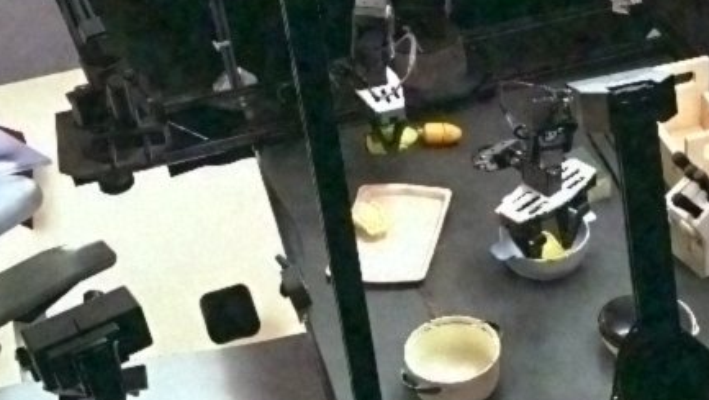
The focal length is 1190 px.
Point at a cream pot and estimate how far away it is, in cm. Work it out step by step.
Location: (460, 351)
Edge pixels: (404, 357), (499, 367)
Size in the image = sqrt((499 - 404)**2 + (367 - 357)**2) = 96 px
Physical size ~ 11.5 cm
Distance from the camera = focal length * physical size / size in the image = 1190 * 11.5 / 96 = 142.6 cm
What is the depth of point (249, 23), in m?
2.02
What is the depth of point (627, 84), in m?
1.13
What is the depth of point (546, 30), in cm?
218.3
